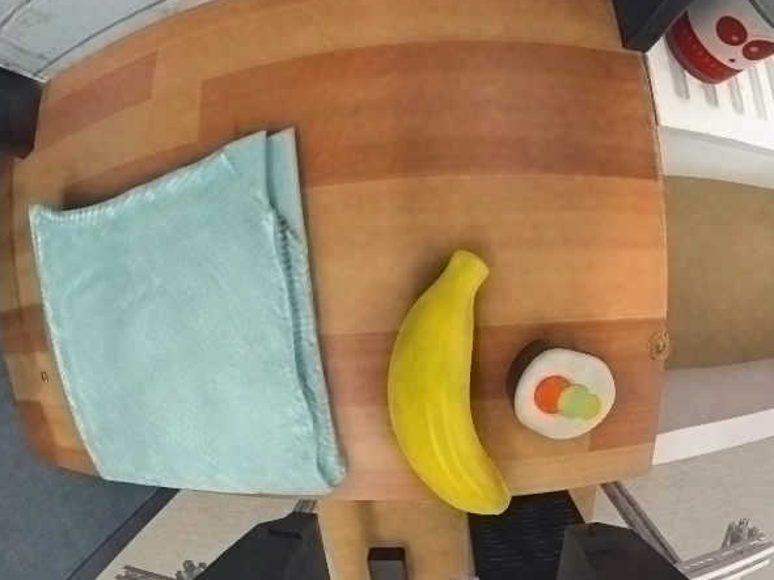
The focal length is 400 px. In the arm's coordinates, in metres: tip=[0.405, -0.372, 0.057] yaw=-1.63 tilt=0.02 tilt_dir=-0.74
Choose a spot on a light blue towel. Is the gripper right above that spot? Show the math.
Light blue towel: pixel (135, 280)
Where the gripper would land: (439, 439)
Error right in the picture ~ -0.132 m
Error up in the picture ~ 0.055 m
Picture right, in the arm's axes = (cos(yaw), sin(yaw)) = (cos(-1.63), sin(-1.63)) = (-0.059, -0.998)
Picture up, in the arm's axes = (-sin(yaw), cos(yaw)) = (0.998, -0.059)
Move = error right * picture right + error up * picture up = -0.132 * (-0.059, -0.998) + 0.055 * (0.998, -0.059) = (0.063, 0.128) m
New position = tip + move = (0.405, -0.372) + (0.063, 0.128) = (0.468, -0.244) m
Distance to move = sqrt(0.063**2 + 0.128**2) = 0.143 m
Lined up (within 0.02 m)? 0.143 >= 0.02, so no
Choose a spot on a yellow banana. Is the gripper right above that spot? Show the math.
Yellow banana: pixel (423, 377)
Where the gripper would land: (439, 439)
Error right in the picture ~ -0.005 m
Error up in the picture ~ 0.021 m
Picture right, in the arm's axes = (cos(yaw), sin(yaw)) = (cos(-1.63), sin(-1.63)) = (-0.059, -0.998)
Picture up, in the arm's axes = (-sin(yaw), cos(yaw)) = (0.998, -0.059)
Move = error right * picture right + error up * picture up = -0.005 * (-0.059, -0.998) + 0.021 * (0.998, -0.059) = (0.021, 0.004) m
New position = tip + move = (0.405, -0.372) + (0.021, 0.004) = (0.426, -0.368) m
Distance to move = sqrt(0.021**2 + 0.004**2) = 0.021 m
Lined up (within 0.02 m)? 0.021 >= 0.02, so no
